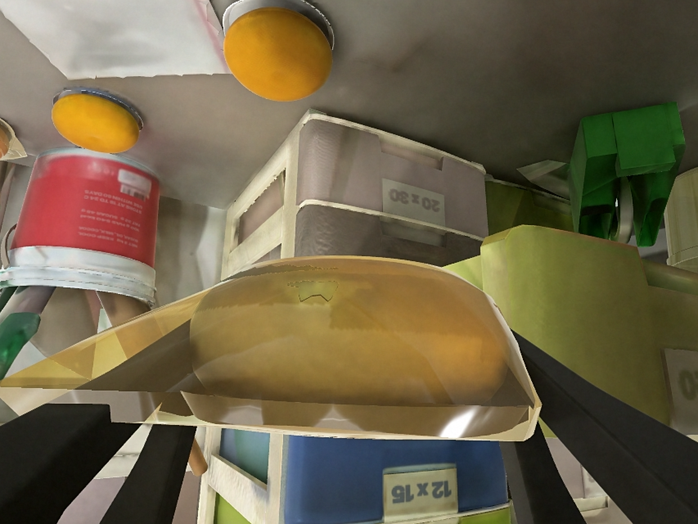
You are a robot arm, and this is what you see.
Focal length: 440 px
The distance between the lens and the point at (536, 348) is 98 mm.
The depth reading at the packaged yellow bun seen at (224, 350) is 77 mm.
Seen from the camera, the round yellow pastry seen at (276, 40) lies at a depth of 320 mm.
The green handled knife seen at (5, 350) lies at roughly 397 mm from the camera.
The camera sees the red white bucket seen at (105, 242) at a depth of 522 mm.
